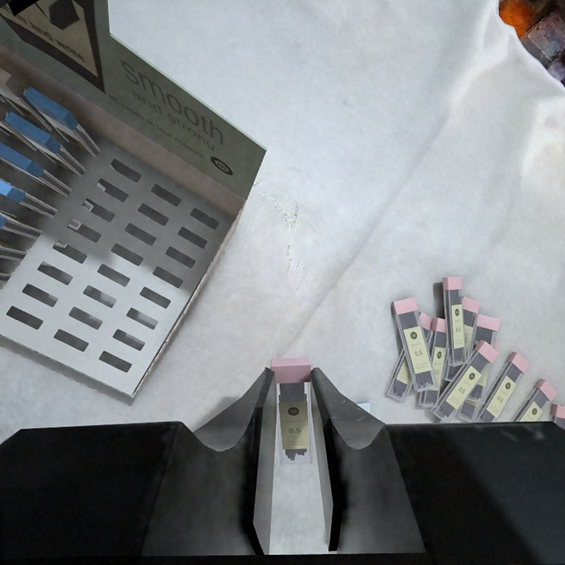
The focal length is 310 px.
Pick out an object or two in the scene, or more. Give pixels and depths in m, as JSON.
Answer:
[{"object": "pink capped clear case", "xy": [459, 388], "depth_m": 0.251}, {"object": "blue capped clear case", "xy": [52, 152], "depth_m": 0.146}]

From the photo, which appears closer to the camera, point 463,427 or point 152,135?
point 463,427

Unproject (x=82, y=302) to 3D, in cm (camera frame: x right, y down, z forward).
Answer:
(-11.3, 1.1, 17.3)

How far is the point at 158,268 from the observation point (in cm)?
21.4

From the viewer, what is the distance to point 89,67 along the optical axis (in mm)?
108

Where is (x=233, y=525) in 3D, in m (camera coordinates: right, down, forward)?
(-0.010, 0.049, 0.062)

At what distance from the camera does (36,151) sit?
0.171 m

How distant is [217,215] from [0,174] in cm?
11.6

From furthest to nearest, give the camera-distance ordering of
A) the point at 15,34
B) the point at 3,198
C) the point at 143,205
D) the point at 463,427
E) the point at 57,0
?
the point at 143,205 > the point at 3,198 > the point at 15,34 > the point at 57,0 > the point at 463,427

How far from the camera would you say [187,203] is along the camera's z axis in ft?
0.617

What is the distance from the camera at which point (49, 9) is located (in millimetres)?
88

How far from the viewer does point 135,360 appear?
7.02 inches

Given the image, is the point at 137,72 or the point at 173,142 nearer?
the point at 137,72

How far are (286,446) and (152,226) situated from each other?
5.73 inches

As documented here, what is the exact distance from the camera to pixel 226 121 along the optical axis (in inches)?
3.58

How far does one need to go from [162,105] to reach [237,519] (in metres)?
0.123

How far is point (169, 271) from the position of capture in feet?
0.604

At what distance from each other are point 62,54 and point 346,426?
155 millimetres
